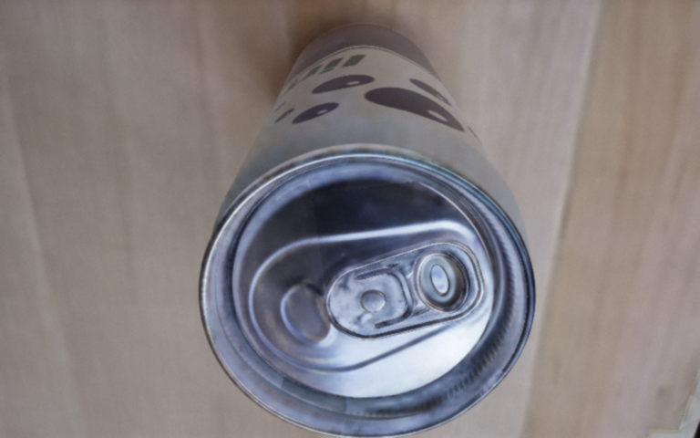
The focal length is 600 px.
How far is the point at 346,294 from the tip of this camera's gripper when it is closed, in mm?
16

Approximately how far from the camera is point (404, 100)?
0.321 feet

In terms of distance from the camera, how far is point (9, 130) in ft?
0.721

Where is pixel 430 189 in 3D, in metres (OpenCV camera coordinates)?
(0.011, -0.004, 0.086)

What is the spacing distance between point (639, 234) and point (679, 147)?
0.035m

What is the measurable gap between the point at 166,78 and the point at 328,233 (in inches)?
5.79

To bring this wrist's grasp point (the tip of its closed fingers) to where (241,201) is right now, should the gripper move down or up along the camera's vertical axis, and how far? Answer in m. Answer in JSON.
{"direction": "up", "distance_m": 0.017}

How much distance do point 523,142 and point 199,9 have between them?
0.400 feet

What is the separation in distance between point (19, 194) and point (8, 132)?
24 mm

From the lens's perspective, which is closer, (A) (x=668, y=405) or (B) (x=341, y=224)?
(B) (x=341, y=224)

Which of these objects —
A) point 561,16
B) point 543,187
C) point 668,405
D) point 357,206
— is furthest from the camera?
point 668,405

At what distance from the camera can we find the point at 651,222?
230mm

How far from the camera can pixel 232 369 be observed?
0.094 m

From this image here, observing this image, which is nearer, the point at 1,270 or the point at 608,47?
the point at 608,47

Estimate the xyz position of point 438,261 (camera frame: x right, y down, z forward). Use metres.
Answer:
(0.013, 0.006, 0.089)

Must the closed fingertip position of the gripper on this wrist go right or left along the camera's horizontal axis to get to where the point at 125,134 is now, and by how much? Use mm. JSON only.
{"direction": "left", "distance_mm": 75}

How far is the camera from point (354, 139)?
8.4cm

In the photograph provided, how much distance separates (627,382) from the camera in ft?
0.855

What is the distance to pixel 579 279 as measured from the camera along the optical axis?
24.1 centimetres

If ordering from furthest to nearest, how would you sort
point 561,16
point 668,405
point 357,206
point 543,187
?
point 668,405, point 543,187, point 561,16, point 357,206

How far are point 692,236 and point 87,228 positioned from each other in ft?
0.768

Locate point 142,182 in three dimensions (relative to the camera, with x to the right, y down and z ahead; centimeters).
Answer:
(-7.8, -1.4, 22.7)

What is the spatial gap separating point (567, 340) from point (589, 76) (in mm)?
110

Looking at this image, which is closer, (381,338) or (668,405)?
(381,338)

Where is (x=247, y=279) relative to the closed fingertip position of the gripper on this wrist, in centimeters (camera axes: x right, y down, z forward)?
(-0.9, -0.6, 1.5)

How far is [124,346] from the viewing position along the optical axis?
0.845 feet

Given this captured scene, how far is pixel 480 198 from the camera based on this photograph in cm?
8.1
